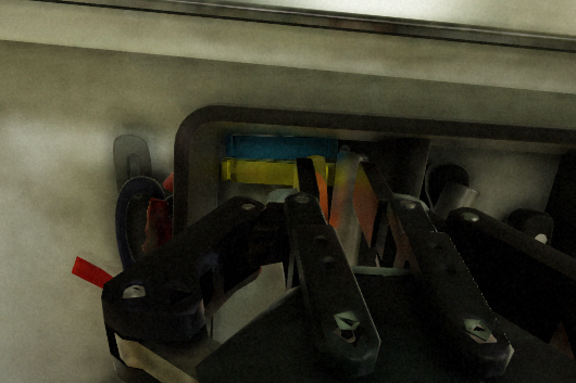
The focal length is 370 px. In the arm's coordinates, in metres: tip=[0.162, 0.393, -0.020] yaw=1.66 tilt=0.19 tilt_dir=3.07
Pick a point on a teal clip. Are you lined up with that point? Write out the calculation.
Teal clip: at (239, 143)
Going straight down, the gripper lands at: (321, 165)
Offset right in the image ≈ -0.044 m
Offset up in the image ≈ 0.008 m
Image right, in the arm's axes = (cos(yaw), sin(yaw)) = (cos(1.66), sin(1.66)) = (-0.089, 0.996)
Image up, in the arm's axes = (-sin(yaw), cos(yaw)) = (-0.996, -0.089)
Move = offset right * image right + offset up * image up = -0.044 * (-0.089, 0.996) + 0.008 * (-0.996, -0.089) = (-0.004, -0.045) m
Goal = tip + move = (0.162, 0.393) + (-0.004, -0.045) = (0.158, 0.348) m
Length of the move = sqrt((-0.004)^2 + (-0.045)^2) = 0.045 m
Lined up (within 0.02 m)? 0.045 >= 0.02, so no
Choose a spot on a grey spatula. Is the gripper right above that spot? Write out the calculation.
Grey spatula: at (120, 152)
Going straight down, the gripper lands at: (321, 165)
Offset right in the image ≈ -0.113 m
Offset up in the image ≈ -0.001 m
Image right, in the arm's axes = (cos(yaw), sin(yaw)) = (cos(1.66), sin(1.66)) = (-0.089, 0.996)
Image up, in the arm's axes = (-sin(yaw), cos(yaw)) = (-0.996, -0.089)
Move = offset right * image right + offset up * image up = -0.113 * (-0.089, 0.996) + (-0.001) * (-0.996, -0.089) = (0.011, -0.112) m
Goal = tip + move = (0.162, 0.393) + (0.011, -0.112) = (0.173, 0.281) m
Length of the move = sqrt(0.011^2 + (-0.112)^2) = 0.113 m
Lined up (within 0.02 m)? 0.113 >= 0.02, so no
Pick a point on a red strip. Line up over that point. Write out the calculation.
Red strip: at (87, 268)
Going straight down, the gripper lands at: (321, 165)
Offset right in the image ≈ -0.144 m
Offset up in the image ≈ -0.083 m
Image right, in the arm's axes = (cos(yaw), sin(yaw)) = (cos(1.66), sin(1.66)) = (-0.089, 0.996)
Image up, in the arm's axes = (-sin(yaw), cos(yaw)) = (-0.996, -0.089)
Move = offset right * image right + offset up * image up = -0.144 * (-0.089, 0.996) + (-0.083) * (-0.996, -0.089) = (0.095, -0.136) m
Goal = tip + move = (0.162, 0.393) + (0.095, -0.136) = (0.257, 0.257) m
Length of the move = sqrt(0.095^2 + (-0.136)^2) = 0.166 m
Lined up already (within 0.02 m)? 0.166 >= 0.02, so no
